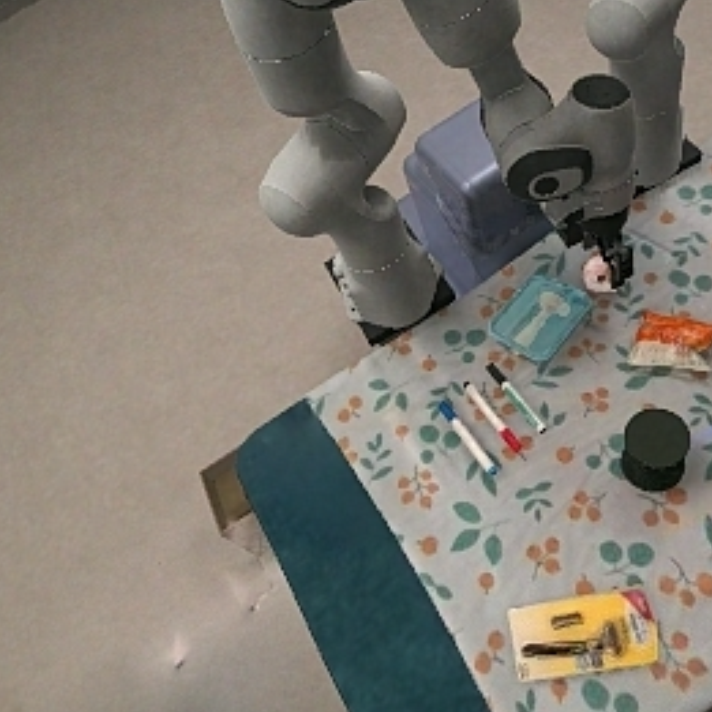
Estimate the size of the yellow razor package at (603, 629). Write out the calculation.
True size: about 18.8 cm
Edges: (510, 644), (654, 622)
Size in the image = sqrt((654 - 510)^2 + (644 - 622)^2) = 146 px
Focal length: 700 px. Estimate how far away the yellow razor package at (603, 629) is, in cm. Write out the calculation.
Distance from the camera = focal length * true size / size in the image = 700 * 18.8 / 146 = 90.1 cm
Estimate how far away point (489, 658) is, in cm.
93.3
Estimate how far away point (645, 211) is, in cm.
121.5
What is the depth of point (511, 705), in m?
0.90
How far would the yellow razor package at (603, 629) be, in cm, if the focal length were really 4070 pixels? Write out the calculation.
Distance from the camera = focal length * true size / size in the image = 4070 * 18.8 / 146 = 524.1 cm
